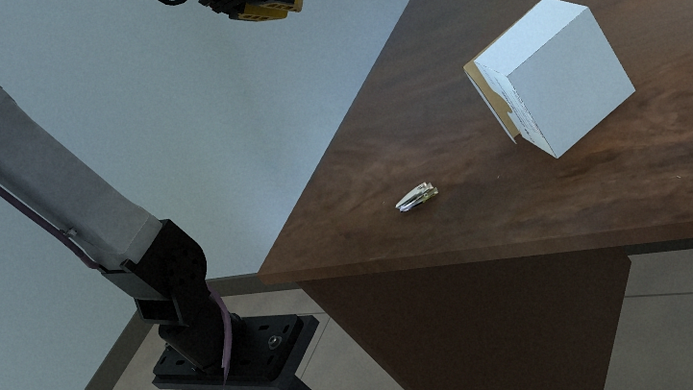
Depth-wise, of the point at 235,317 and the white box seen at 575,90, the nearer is the white box seen at 575,90.
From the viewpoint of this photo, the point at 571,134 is 0.660m away.
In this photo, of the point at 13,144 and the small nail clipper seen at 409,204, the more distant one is the small nail clipper seen at 409,204.
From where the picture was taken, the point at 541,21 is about 0.650m away.
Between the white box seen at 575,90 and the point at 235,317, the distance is 0.401m.
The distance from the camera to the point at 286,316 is 0.732m.
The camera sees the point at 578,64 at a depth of 0.637m.
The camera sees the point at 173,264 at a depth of 0.694m.
